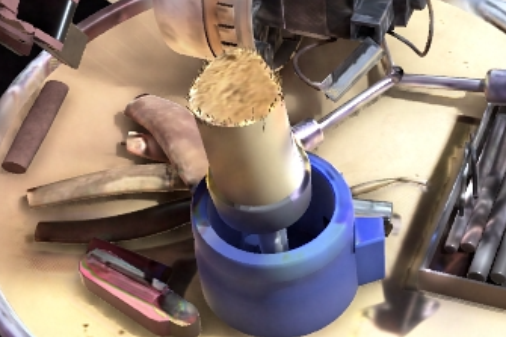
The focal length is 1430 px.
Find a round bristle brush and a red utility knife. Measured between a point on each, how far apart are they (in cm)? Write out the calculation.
Round bristle brush: at (278, 179), depth ≈ 74.9 cm
Red utility knife: at (106, 268), depth ≈ 81.4 cm
Difference across the image ≈ 11.3 cm
Depth difference = 81.4 - 74.9 = 6.5 cm
Total distance = sqrt(difference across the image^2 + depth difference^2) = sqrt(11.3^2 + 6.5^2) = 13.0 cm
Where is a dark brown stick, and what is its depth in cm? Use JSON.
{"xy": [174, 213], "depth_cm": 84.0}
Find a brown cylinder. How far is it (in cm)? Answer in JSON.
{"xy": [44, 120], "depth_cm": 89.8}
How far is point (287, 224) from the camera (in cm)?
77.7
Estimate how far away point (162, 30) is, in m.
0.881
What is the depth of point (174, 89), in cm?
93.0
